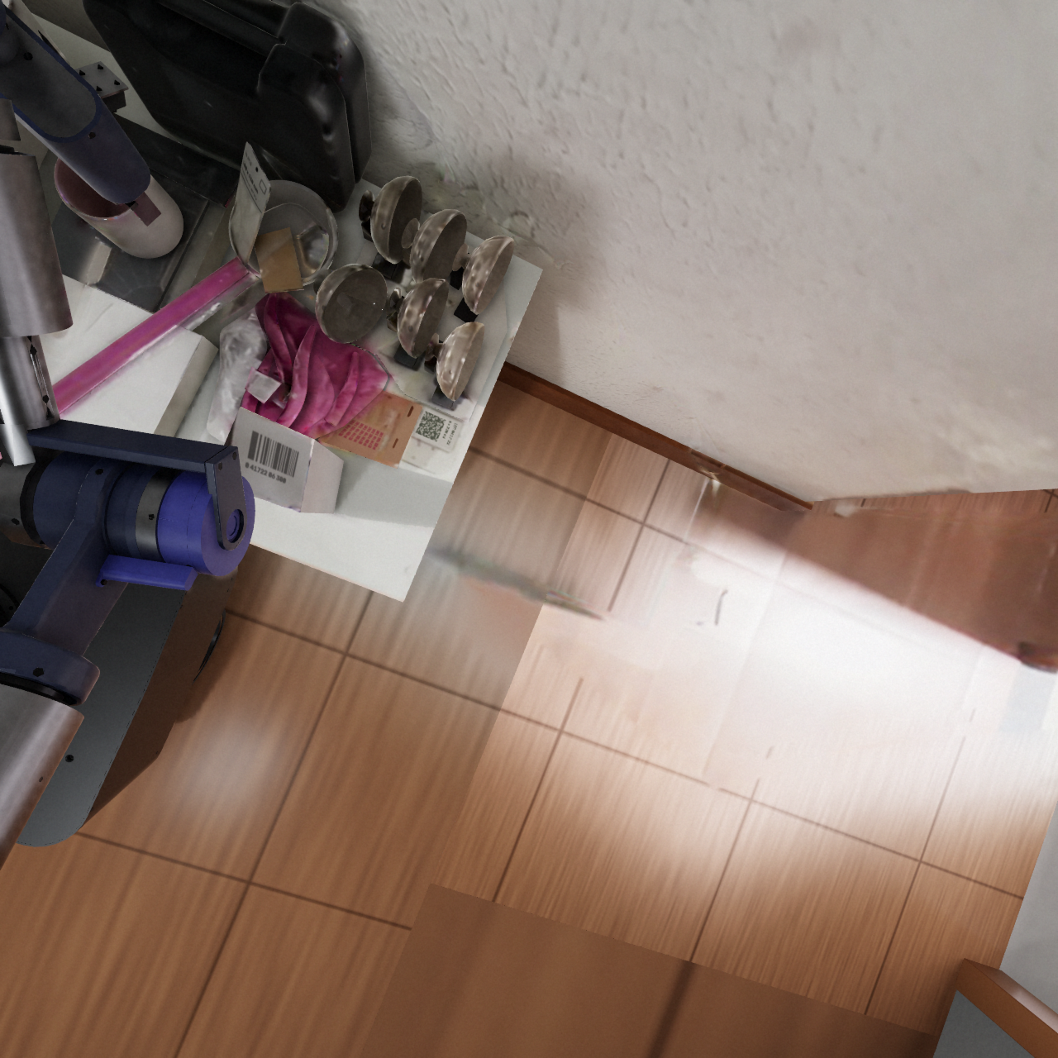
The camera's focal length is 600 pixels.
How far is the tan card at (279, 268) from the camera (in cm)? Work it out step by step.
Physical size ≈ 7.0 cm
Opposite edges: (271, 232), (284, 291)
Size in the image = √((284 − 271)² + (291 − 232)²) = 60 px
Distance = focal length × physical size ÷ size in the image = 600 × 7.0 ÷ 60 = 70.0 cm
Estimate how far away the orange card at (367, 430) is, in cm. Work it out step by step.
Physical size ≈ 9.0 cm
Opposite edges: (358, 454), (383, 391)
Size in the image = √((383 − 358)² + (454 − 391)²) = 68 px
Distance = focal length × physical size ÷ size in the image = 600 × 9.0 ÷ 68 = 79.4 cm
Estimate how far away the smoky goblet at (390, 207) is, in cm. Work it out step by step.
Physical size ≈ 8.3 cm
Opposite edges: (375, 245), (404, 176)
Size in the image = √((404 − 375)² + (245 − 176)²) = 75 px
Distance = focal length × physical size ÷ size in the image = 600 × 8.3 ÷ 75 = 66.4 cm
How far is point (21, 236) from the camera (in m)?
0.337
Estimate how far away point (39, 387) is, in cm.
38.7
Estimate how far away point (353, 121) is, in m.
0.636
